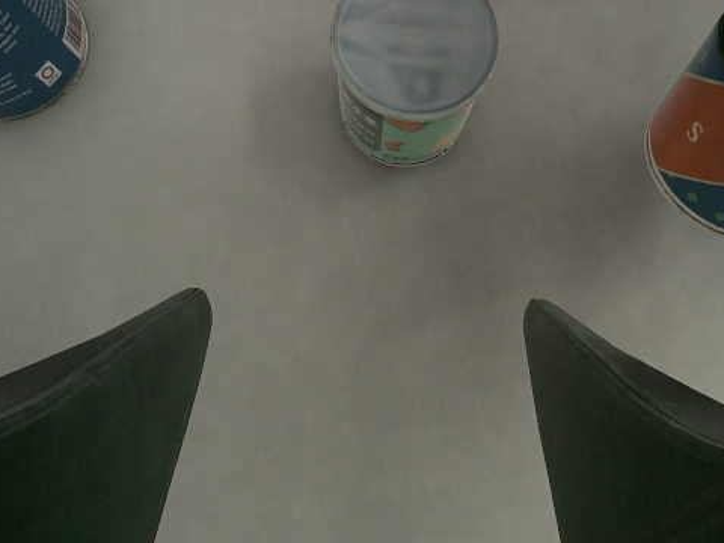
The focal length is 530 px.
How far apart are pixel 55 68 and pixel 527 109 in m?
0.231

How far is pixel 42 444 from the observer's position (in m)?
0.081

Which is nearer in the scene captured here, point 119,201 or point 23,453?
point 23,453

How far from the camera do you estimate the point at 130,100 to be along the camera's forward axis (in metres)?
0.278

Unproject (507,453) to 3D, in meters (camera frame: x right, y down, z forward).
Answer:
(0.071, 0.088, 0.253)

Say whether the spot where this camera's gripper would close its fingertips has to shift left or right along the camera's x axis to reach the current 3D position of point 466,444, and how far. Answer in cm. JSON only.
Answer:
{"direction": "right", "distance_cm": 4.9}

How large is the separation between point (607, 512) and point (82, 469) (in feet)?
0.299

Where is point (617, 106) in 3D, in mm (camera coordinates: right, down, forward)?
(138, -89, 277)

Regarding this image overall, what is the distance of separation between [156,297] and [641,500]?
0.765ft

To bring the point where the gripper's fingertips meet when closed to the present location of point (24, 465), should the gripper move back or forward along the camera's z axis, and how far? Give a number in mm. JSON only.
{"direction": "back", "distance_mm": 62}

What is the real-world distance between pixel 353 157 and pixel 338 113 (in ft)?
0.081

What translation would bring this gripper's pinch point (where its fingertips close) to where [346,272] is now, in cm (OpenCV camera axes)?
(-0.9, -0.5, 12.6)

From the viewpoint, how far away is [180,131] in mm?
275

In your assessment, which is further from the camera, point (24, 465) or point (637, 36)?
point (637, 36)

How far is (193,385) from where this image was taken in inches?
5.46

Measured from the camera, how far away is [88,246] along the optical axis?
267 millimetres

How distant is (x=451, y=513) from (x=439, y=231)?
13.6 centimetres

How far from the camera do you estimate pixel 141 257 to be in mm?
267

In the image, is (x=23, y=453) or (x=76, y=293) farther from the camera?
(x=76, y=293)

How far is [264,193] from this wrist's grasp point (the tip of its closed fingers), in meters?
0.147

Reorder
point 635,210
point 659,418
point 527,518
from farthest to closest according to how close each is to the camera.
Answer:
1. point 635,210
2. point 527,518
3. point 659,418

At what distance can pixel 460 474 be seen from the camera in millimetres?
252

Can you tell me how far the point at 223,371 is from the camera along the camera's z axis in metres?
0.259

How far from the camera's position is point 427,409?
0.256 metres

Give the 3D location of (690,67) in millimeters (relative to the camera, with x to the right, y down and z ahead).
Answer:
(129, -80, 201)

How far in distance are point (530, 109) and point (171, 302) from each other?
0.220 m

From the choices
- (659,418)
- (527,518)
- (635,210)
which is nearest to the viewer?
(659,418)
